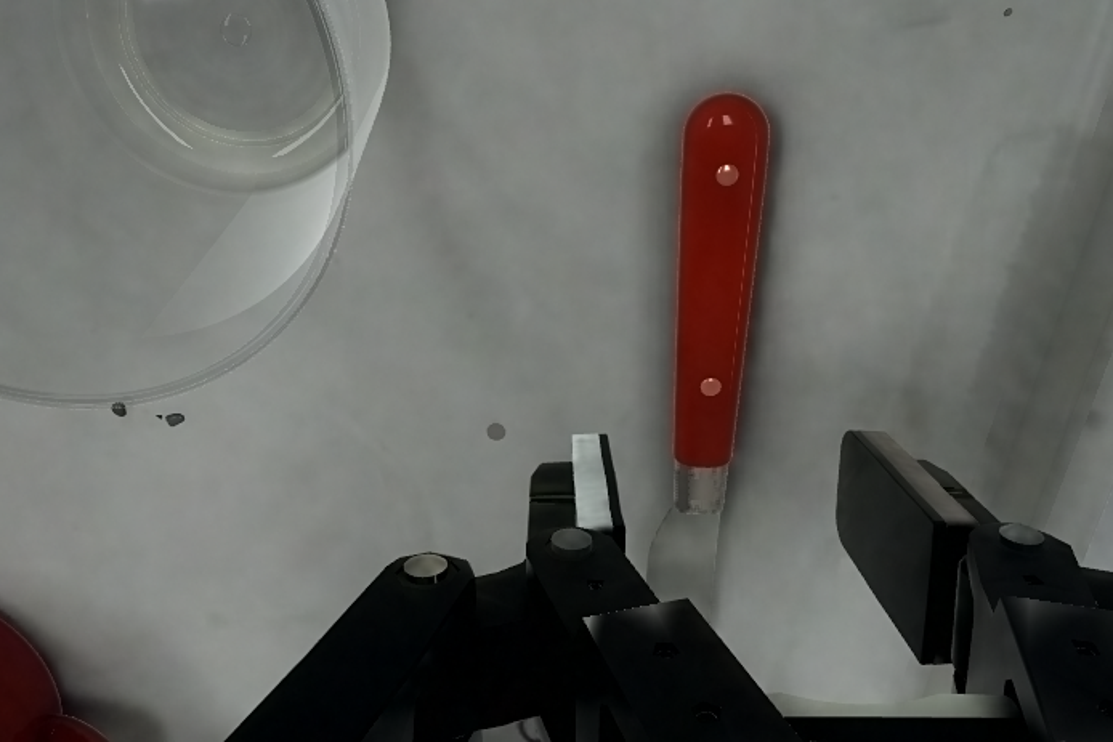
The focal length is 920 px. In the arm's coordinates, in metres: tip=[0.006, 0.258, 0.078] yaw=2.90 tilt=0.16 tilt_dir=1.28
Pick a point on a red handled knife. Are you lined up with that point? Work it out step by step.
Red handled knife: at (720, 229)
Spot straight below the gripper: (686, 368)
Error right in the picture ≈ 0.005 m
Error up in the picture ≈ 0.033 m
Picture right, in the arm's axes = (cos(yaw), sin(yaw)) = (cos(2.90), sin(2.90)) = (-0.971, 0.239)
Picture up, in the arm's axes = (-sin(yaw), cos(yaw)) = (-0.239, -0.971)
Move = error right × picture right + error up × picture up = 0.005 × (-0.971, 0.239) + 0.033 × (-0.239, -0.971) = (-0.013, -0.031) m
Goal = tip + move = (0.006, 0.258) + (-0.013, -0.031) = (-0.007, 0.227) m
Distance to move = √((-0.013)² + (-0.031)²) = 0.034 m
Lined up (within 0.02 m)? 0.034 ≥ 0.02, so no
